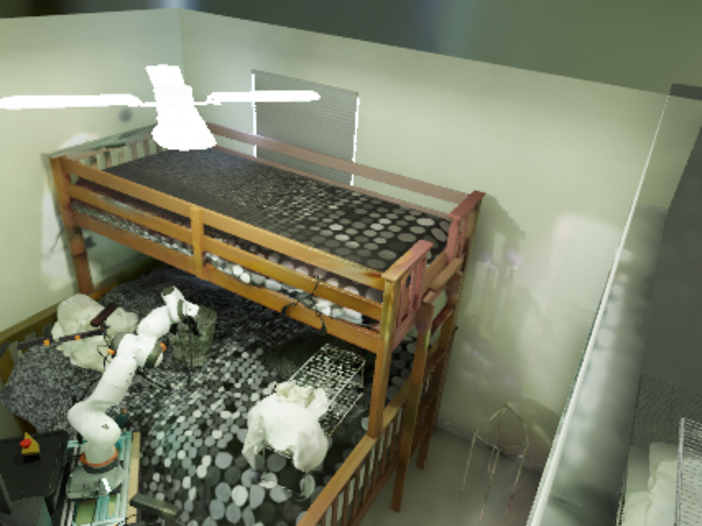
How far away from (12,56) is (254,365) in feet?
6.58

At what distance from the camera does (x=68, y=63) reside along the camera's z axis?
9.829ft

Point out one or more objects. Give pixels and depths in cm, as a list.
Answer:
- white cloth [293, 429]: 227.6 cm

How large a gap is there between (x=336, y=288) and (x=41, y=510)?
1393 millimetres

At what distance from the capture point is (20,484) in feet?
7.20

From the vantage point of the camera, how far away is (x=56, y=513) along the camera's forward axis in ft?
7.34

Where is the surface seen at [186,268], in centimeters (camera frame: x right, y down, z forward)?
(-83.4, 3.0, 277.9)

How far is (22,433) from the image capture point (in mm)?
3317

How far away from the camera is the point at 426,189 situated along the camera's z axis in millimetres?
3012

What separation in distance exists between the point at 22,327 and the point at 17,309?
180 millimetres

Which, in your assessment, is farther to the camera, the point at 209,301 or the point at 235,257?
the point at 209,301

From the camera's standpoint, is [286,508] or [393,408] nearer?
[286,508]

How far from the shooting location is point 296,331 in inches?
135.27

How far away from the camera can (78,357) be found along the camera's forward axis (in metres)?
3.02

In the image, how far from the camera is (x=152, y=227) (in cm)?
278.4

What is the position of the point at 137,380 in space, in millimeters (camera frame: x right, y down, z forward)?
(-1155, 637, 2972)

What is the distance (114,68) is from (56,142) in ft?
1.83
